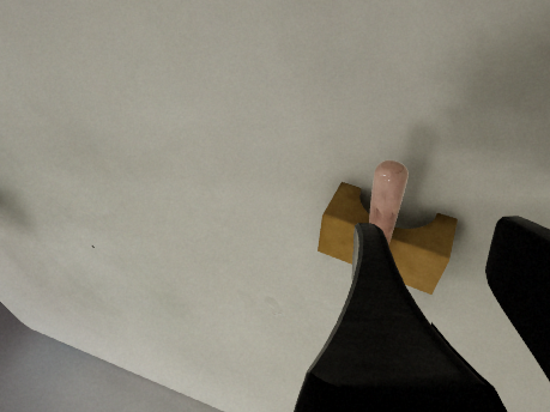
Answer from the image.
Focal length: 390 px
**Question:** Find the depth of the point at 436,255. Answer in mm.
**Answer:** 165

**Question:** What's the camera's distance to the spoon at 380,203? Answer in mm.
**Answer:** 147

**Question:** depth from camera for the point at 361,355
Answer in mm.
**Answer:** 53

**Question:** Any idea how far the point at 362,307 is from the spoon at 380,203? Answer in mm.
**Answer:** 85

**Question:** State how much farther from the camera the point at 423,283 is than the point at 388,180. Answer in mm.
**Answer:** 42

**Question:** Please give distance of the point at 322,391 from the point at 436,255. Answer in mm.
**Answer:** 135

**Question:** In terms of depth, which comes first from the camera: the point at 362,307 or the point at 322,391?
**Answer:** point at 322,391

